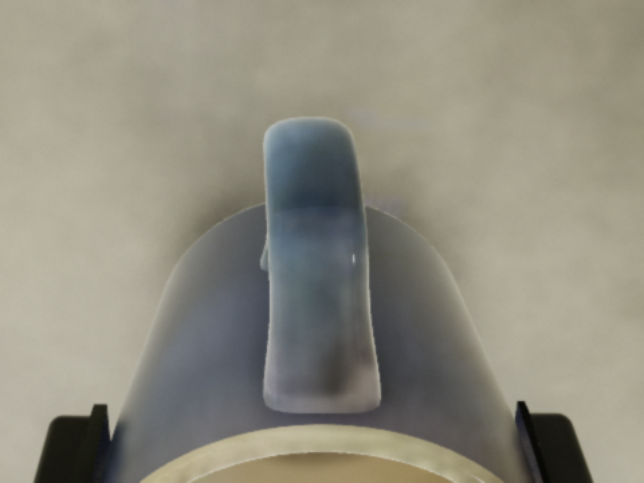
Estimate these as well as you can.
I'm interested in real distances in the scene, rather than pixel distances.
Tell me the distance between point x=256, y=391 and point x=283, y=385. I get 7 mm.
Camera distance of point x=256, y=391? That's 119 mm.
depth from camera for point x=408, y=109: Maybe 179 mm.
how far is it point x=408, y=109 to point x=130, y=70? Roughly 49 mm in a straight line.
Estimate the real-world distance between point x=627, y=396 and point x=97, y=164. ~117 mm
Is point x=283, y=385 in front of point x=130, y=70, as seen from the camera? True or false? true
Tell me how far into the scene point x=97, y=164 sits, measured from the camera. Close to 183 mm.
